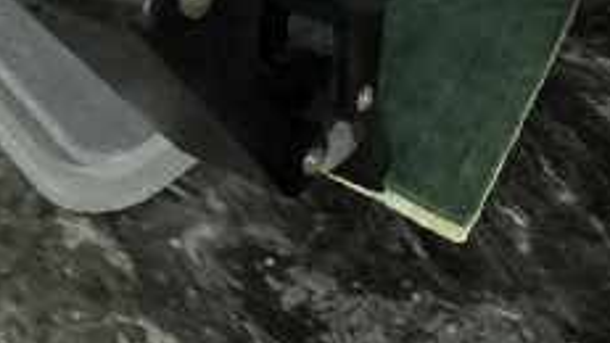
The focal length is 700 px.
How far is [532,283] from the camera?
0.226m

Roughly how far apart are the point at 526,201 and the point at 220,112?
6.64 inches

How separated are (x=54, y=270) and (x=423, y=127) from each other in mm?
145

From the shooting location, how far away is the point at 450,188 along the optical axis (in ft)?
0.544

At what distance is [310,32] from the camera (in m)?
0.190

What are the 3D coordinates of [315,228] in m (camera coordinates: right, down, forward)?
(0.004, 0.019, 0.244)

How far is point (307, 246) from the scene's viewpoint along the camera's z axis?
241 millimetres

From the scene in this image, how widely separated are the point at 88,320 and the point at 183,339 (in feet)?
0.109

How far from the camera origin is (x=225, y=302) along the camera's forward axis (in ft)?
0.776

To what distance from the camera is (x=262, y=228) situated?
0.807 feet

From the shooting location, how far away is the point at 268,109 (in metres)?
0.106

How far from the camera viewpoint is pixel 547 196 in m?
0.238

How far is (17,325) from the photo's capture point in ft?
0.793

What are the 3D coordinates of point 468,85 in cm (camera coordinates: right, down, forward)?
(4.3, -2.2, 17.7)

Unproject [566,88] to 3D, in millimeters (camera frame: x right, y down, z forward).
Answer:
(99, -31, 255)
